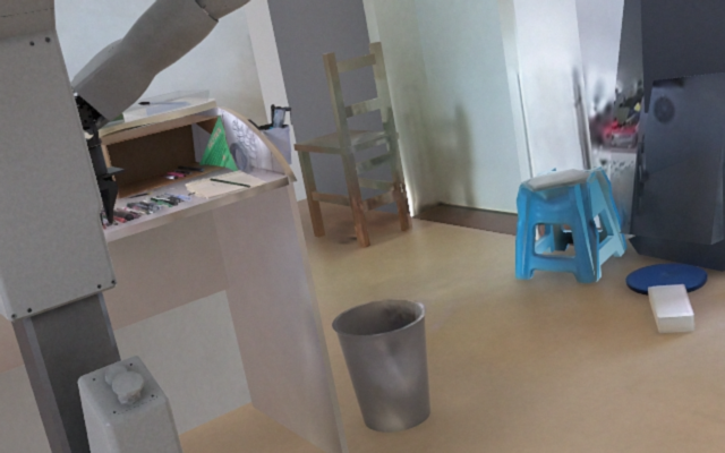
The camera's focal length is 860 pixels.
Is the blue stool at pixel (579, 213) or the cream notepad at pixel (205, 186) the nearer one?
=> The cream notepad
Is the spot at (74, 336) or the white box at pixel (671, 314) the nearer one?
=> The spot at (74, 336)
Is the green printed card at pixel (213, 151) or the spot at (62, 195) the nearer one?
=> The spot at (62, 195)
Is the spot at (15, 268) or the spot at (559, 205) the nearer one?
=> The spot at (15, 268)
Is the spot at (391, 421) or the spot at (82, 204) the nearer one?
=> The spot at (82, 204)
the depth at the spot at (128, 134)?
=> 2.03 m
The white box at pixel (671, 314) from the blue stool at pixel (579, 213), distance?
=> 0.54 m
